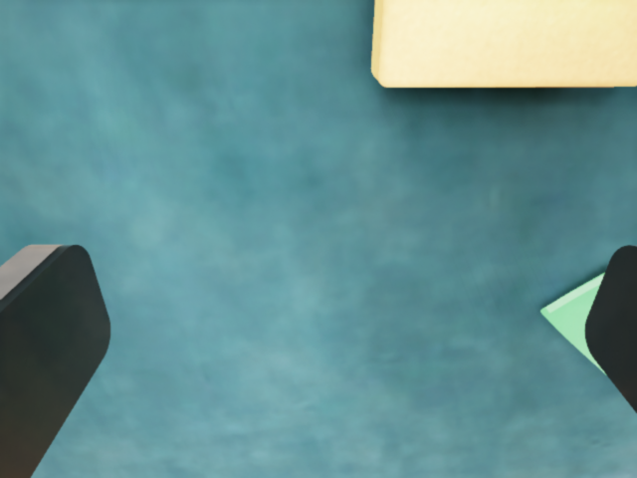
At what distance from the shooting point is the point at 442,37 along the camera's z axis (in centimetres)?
9.7

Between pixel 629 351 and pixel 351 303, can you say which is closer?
pixel 629 351

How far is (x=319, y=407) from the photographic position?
18.9cm

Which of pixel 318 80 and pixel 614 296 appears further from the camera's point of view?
pixel 318 80

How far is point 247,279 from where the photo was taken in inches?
6.08

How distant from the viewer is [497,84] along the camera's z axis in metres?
0.102

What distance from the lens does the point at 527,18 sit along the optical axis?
0.311 ft

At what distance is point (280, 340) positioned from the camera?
16.9 centimetres

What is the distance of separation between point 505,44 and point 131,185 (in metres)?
0.115

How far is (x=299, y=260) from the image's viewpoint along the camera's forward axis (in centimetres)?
15.1

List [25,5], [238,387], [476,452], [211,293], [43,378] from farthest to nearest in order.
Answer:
[476,452] > [238,387] > [211,293] > [25,5] > [43,378]

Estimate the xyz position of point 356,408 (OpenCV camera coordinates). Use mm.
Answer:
(17, 77, 189)

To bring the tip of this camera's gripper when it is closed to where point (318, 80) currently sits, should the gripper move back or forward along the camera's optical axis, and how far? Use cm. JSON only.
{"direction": "forward", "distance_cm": 4.5}

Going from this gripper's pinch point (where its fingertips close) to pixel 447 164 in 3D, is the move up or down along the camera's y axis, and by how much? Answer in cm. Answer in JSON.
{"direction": "up", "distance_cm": 3.0}

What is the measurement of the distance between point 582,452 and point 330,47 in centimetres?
22.1

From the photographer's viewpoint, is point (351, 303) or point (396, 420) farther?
point (396, 420)

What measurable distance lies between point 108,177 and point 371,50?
9.1cm

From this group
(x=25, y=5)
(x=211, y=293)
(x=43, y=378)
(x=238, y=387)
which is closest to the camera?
(x=43, y=378)

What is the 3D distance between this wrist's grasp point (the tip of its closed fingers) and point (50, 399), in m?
0.049

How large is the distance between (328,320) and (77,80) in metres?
0.116

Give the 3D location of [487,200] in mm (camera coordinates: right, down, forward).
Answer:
(56, -13, 139)

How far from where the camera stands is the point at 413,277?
0.154 m

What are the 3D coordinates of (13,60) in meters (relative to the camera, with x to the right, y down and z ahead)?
(-0.086, -0.051, 0.118)

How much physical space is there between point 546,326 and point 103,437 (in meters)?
0.205

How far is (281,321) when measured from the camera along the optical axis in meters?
0.164

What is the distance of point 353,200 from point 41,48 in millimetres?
101

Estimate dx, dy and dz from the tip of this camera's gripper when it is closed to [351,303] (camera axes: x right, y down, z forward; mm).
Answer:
(8, 19, 84)
